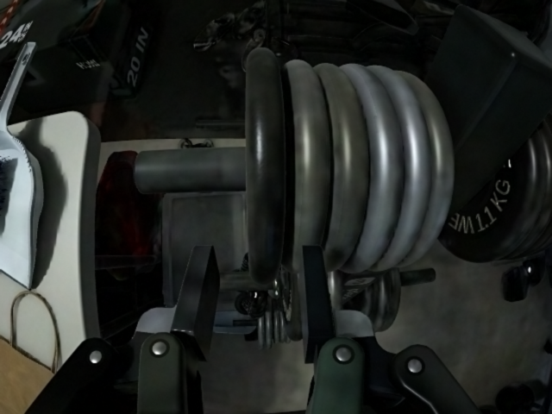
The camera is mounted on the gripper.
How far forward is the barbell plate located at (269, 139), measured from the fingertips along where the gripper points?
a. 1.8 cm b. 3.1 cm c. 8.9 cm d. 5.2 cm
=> a
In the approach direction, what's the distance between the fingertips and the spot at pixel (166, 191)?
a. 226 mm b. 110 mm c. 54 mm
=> c
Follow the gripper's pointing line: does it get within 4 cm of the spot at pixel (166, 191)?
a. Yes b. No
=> b
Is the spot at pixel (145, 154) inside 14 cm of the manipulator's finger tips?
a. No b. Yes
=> b
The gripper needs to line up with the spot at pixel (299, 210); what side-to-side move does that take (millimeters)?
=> right 16 mm
